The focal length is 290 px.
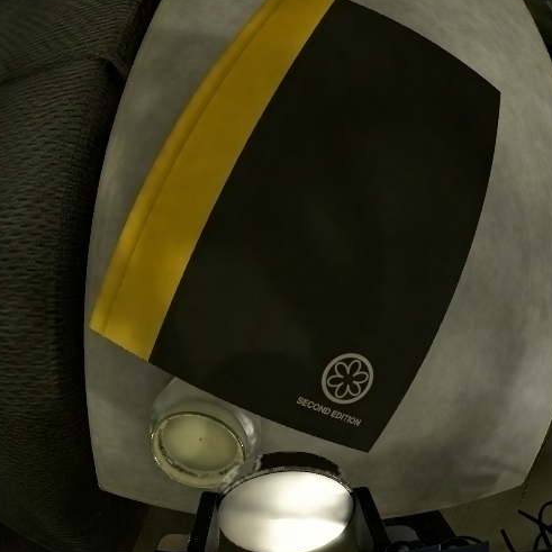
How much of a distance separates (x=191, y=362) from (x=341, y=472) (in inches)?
3.29

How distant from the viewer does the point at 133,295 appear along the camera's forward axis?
4.89 inches

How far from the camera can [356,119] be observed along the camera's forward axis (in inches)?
4.90

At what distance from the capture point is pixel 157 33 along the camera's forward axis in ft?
0.66

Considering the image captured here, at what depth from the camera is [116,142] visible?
203 millimetres

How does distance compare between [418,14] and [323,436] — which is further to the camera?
[418,14]

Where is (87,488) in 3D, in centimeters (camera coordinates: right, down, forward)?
(-27.0, 30.3, 28.0)

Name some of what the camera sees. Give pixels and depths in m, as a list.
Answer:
- black book (326, 188): 0.125 m

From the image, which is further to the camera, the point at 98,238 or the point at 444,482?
the point at 444,482

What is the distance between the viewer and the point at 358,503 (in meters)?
0.10

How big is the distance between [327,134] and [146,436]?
259 millimetres

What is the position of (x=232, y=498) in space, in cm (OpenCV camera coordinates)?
(-1.7, 9.1, 9.5)

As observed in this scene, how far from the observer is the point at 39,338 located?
0.24 m

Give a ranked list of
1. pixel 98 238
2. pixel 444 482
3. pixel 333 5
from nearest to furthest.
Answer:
pixel 333 5 < pixel 98 238 < pixel 444 482

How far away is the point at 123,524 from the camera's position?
37.8 cm

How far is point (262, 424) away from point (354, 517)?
5.04 inches

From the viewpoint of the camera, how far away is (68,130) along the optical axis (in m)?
0.26

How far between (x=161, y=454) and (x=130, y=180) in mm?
203
